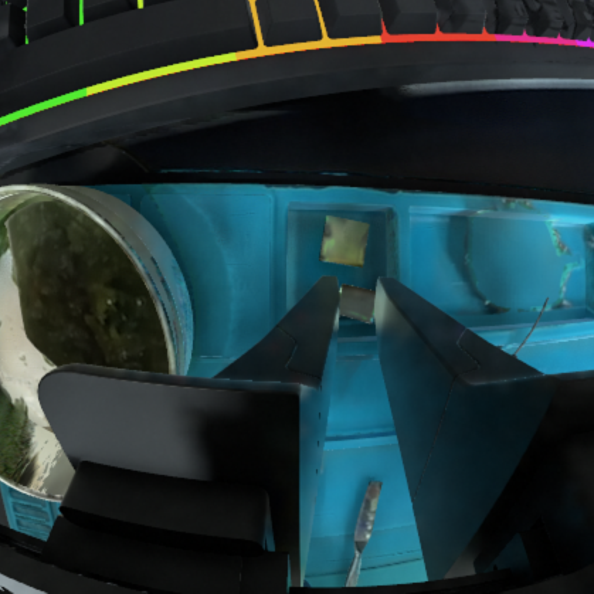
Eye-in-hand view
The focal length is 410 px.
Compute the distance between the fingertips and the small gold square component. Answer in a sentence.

The small gold square component is located 2.6 centimetres from the end effector's fingertips.

